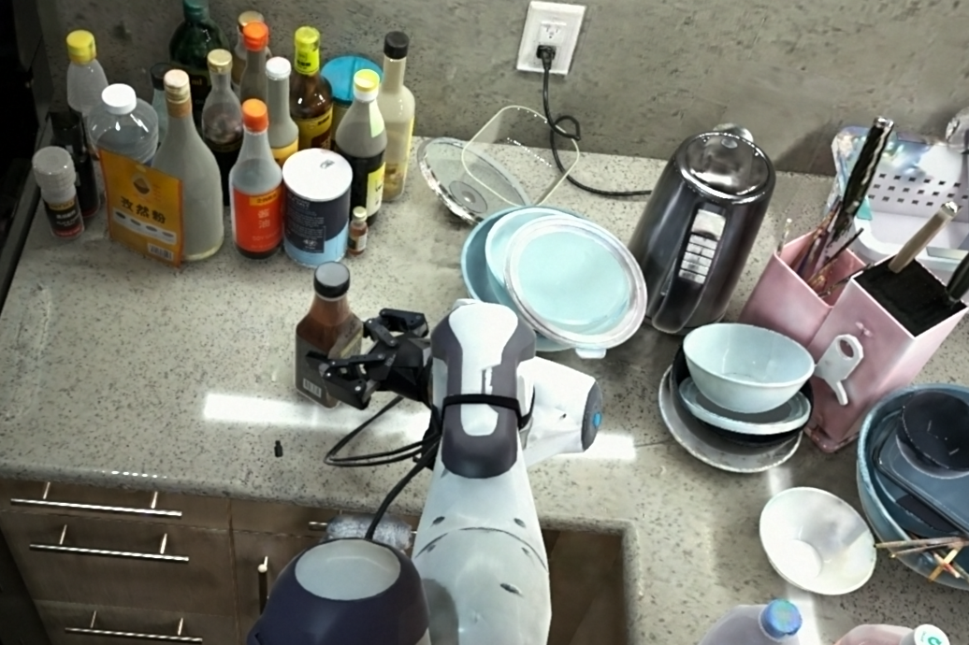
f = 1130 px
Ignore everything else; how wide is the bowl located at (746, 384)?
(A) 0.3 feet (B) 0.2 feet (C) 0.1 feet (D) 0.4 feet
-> (D)
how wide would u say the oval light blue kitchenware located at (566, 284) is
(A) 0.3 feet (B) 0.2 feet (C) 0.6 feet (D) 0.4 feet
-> (C)
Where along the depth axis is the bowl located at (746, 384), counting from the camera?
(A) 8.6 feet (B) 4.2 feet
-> (B)
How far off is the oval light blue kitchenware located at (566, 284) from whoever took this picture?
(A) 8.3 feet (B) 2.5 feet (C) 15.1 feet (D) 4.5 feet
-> (D)
